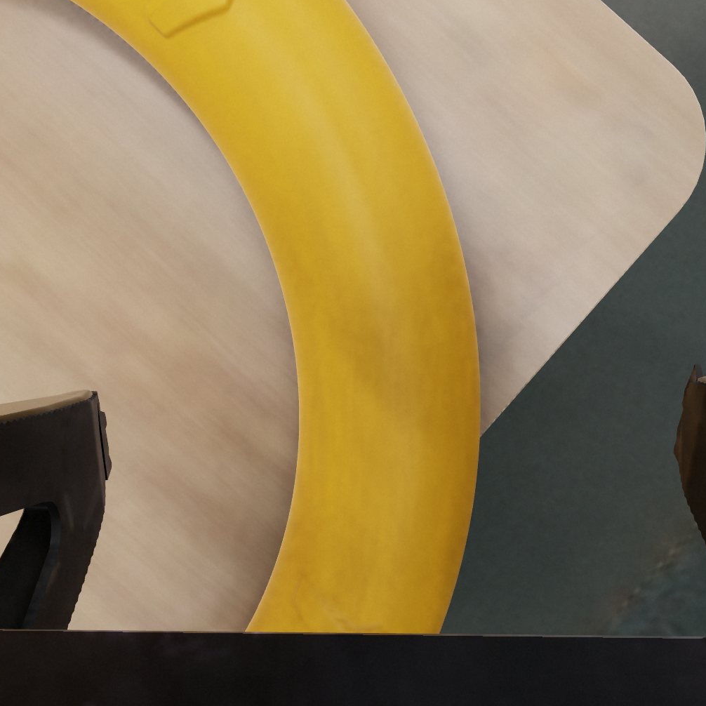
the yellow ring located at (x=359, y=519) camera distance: 15 cm
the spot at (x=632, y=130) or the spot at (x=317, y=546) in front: the spot at (x=317, y=546)
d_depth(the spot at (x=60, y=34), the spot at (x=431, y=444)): 3 cm
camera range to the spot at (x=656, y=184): 18 cm
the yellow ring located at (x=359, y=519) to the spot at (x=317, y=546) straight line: 1 cm
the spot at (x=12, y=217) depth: 19 cm
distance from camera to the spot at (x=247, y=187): 15 cm
